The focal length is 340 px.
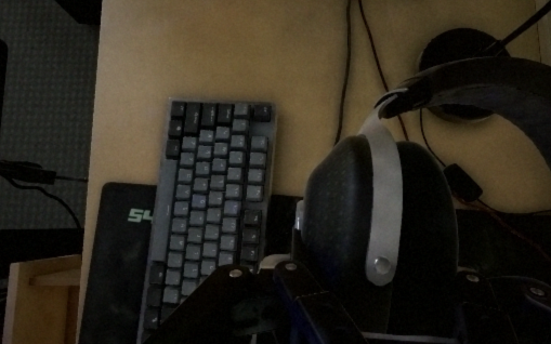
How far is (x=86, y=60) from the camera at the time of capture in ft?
4.228

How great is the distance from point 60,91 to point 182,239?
3.838 feet

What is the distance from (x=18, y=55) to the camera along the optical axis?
1.302 metres

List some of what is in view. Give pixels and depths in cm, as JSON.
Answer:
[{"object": "black headphones", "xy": [352, 207], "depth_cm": 12.2}]

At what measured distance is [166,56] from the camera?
45.5 centimetres

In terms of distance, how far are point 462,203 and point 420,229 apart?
0.332m

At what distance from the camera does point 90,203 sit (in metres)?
0.428

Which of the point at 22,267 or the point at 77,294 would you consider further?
the point at 77,294

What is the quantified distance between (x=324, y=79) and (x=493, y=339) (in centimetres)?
39.5

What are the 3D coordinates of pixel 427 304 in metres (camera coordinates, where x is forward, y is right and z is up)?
(0.114, 0.052, -0.046)

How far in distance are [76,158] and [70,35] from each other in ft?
1.526

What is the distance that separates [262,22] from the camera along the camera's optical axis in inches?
17.98

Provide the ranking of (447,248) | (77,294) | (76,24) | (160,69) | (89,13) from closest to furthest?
(447,248) → (160,69) → (77,294) → (89,13) → (76,24)

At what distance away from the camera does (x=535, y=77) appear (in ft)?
0.599

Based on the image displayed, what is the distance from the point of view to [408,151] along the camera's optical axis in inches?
5.58

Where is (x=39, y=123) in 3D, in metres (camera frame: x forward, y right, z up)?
(1.258, -0.832, 0.169)

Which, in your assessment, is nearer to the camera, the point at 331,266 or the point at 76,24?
the point at 331,266

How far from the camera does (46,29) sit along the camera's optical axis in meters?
1.314
